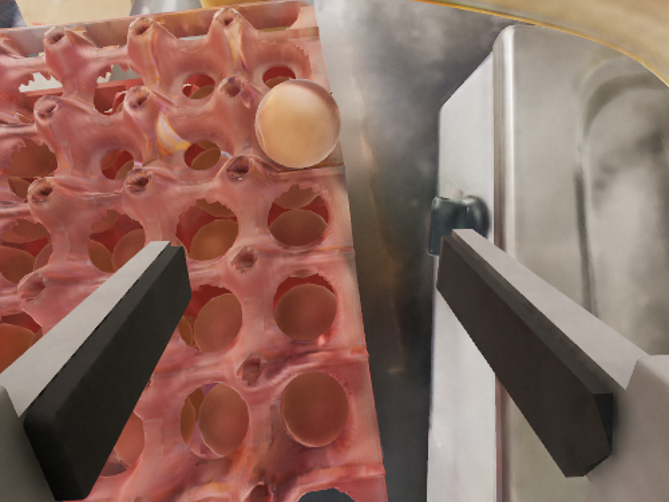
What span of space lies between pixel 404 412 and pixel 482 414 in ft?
0.293

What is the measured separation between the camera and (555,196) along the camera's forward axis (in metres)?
0.230

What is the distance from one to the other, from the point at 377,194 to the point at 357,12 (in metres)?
0.206

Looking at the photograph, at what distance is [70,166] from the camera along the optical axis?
19.6cm

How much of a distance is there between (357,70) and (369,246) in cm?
18.3

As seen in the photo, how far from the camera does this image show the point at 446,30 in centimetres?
39.8

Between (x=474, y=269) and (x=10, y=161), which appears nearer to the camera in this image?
(x=474, y=269)

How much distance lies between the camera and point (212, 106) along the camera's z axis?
0.203m

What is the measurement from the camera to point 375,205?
34.5 centimetres

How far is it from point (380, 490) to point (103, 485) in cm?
12.3

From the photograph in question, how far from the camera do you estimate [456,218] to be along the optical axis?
0.264m

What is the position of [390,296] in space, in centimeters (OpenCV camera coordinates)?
(4.6, 3.8, 32.5)

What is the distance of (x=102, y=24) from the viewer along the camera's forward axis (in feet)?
0.733

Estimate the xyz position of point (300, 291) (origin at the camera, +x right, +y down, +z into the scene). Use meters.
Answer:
(-0.020, 0.022, 0.213)

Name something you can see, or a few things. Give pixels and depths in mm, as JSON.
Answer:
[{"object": "brown egg", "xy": [292, 130], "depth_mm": 173}, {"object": "red egg tray", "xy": [341, 351], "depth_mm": 180}]

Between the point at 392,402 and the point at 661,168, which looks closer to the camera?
the point at 661,168

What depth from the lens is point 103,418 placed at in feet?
0.145

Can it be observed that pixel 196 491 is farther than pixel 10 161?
No
